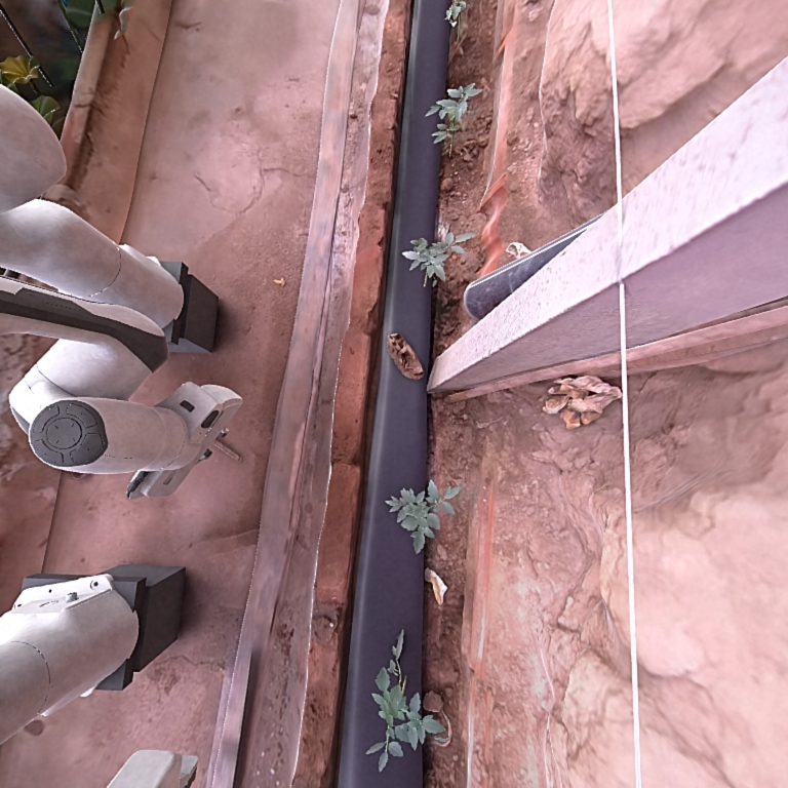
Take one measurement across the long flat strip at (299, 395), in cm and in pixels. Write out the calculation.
Real size: about 7.8 cm
Edge pixels: (280, 392), (314, 398)
Size in the image = sqrt((314 - 280)^2 + (398 - 392)^2) = 35 px
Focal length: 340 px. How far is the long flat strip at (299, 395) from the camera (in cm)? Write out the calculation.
Depth = focal length * real size / size in the image = 340 * 7.8 / 35 = 75.8 cm
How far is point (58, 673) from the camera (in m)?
0.473
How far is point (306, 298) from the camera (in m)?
0.804
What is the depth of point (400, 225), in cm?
71.9
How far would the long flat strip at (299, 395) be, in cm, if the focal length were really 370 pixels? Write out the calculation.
Depth = focal length * real size / size in the image = 370 * 7.8 / 35 = 82.5 cm
